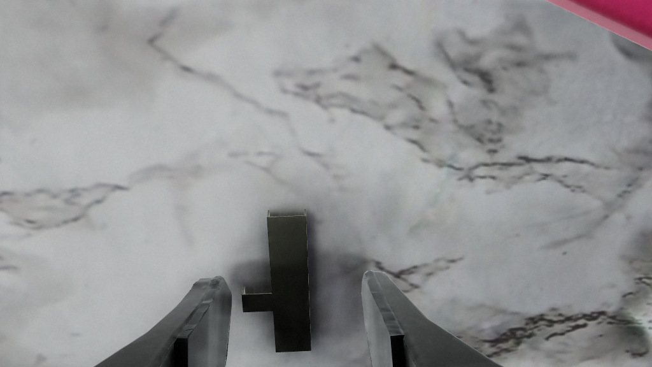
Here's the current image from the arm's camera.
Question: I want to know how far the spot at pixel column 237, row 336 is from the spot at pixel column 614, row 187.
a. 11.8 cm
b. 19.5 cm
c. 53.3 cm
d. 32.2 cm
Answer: a

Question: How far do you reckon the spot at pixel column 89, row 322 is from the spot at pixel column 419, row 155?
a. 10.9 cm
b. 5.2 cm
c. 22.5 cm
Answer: a

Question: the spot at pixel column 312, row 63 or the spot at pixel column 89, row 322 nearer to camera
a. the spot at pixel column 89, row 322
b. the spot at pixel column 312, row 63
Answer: b

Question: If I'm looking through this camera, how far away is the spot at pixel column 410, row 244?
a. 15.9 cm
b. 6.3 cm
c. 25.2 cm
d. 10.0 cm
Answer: a

